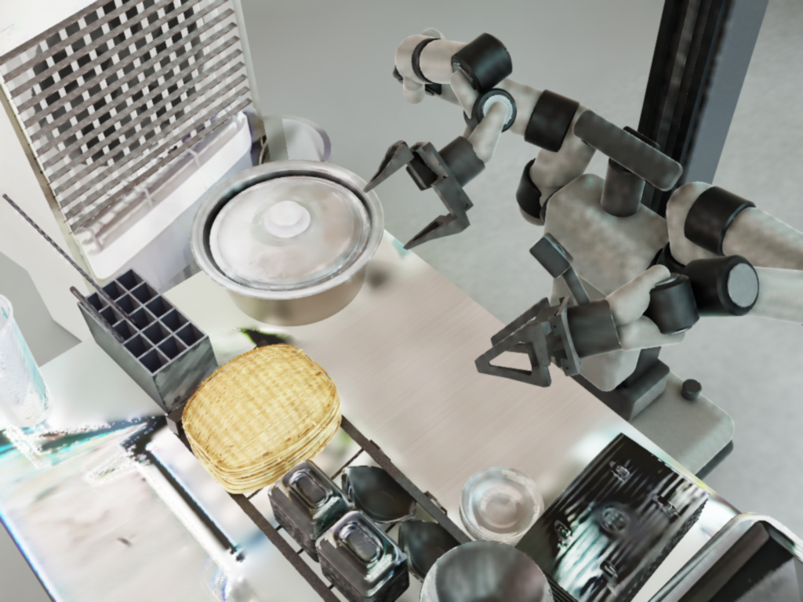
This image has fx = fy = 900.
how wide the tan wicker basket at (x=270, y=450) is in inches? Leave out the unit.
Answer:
7.3
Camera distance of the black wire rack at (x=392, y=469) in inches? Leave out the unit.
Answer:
44.7
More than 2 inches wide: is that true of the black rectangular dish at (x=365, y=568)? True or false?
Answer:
True.
